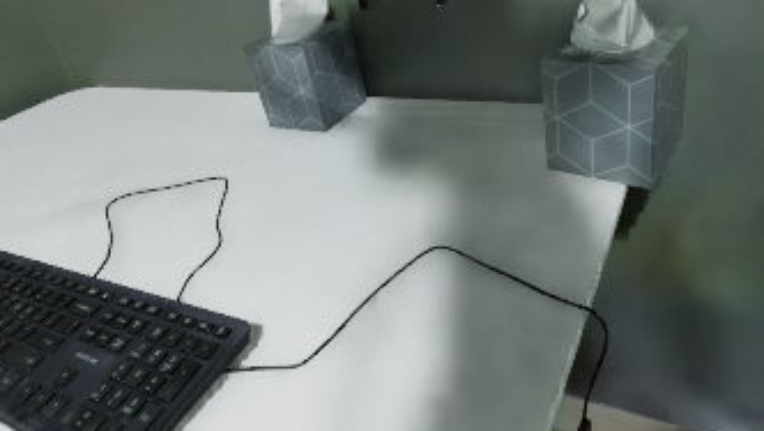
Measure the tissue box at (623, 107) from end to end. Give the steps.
True size ~ 14.9 cm
Opposite edges: (543, 107), (682, 107)
Size in the image = 682 - 543 = 139 px
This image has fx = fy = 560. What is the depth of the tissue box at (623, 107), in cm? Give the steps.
Distance from the camera = focal length * true size / size in the image = 560 * 14.9 / 139 = 60.0 cm
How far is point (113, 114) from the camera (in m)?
1.053
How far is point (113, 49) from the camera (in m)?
1.150
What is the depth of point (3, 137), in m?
1.044
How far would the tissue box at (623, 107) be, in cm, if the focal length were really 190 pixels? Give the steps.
Distance from the camera = focal length * true size / size in the image = 190 * 14.9 / 139 = 20.4 cm
